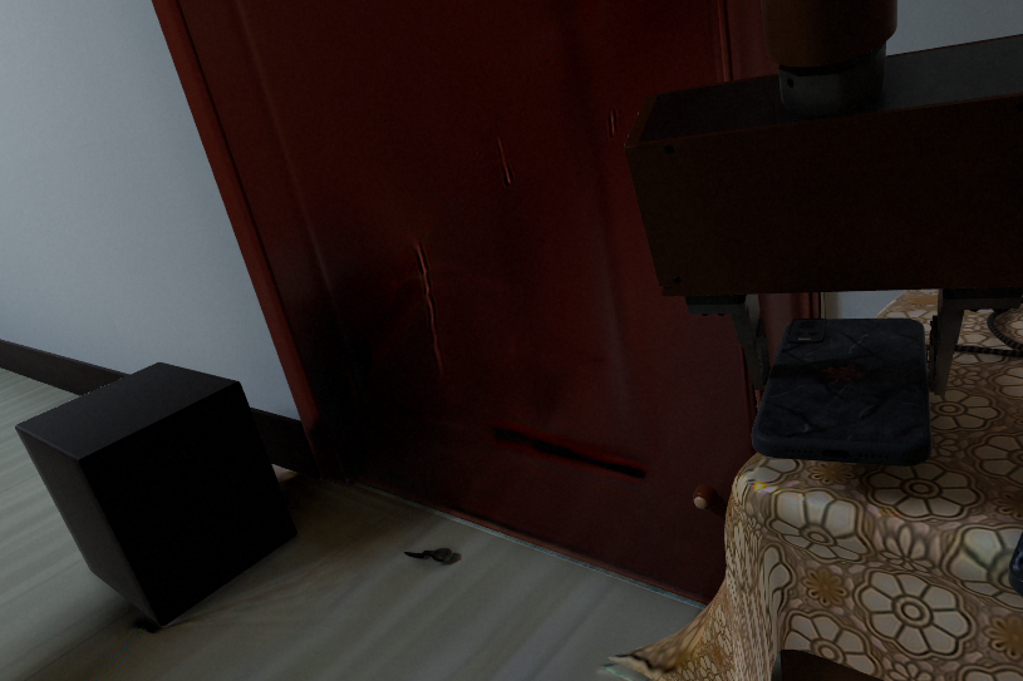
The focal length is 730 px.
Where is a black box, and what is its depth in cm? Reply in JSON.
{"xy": [157, 432], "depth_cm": 109.5}
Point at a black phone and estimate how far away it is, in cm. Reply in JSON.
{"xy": [825, 374], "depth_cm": 38.1}
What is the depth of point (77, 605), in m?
1.25
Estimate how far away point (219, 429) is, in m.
1.17
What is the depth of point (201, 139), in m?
1.22
